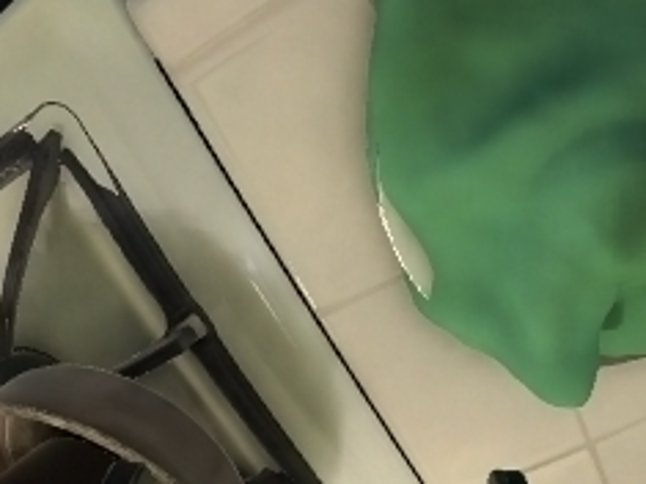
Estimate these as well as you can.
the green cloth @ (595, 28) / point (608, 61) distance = 1.5cm
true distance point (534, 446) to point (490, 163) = 14.2cm
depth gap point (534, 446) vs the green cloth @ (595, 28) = 8.1cm
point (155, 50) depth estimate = 20.6cm
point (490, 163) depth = 16.2cm
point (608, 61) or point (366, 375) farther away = Point (366, 375)
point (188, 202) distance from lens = 22.6cm
